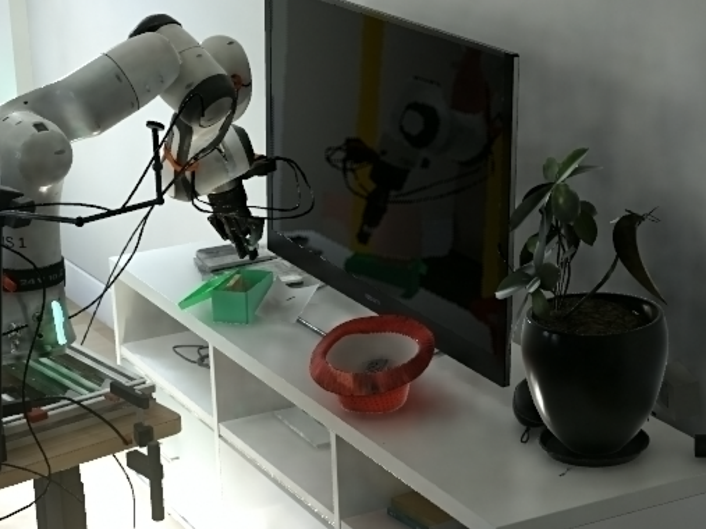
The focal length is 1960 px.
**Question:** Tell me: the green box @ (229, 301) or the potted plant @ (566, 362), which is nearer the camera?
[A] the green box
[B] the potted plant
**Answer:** B

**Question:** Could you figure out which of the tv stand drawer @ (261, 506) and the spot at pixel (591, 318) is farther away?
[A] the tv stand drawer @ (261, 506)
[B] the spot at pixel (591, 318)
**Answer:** A

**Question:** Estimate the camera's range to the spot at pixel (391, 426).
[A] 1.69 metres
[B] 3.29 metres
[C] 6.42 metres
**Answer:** B

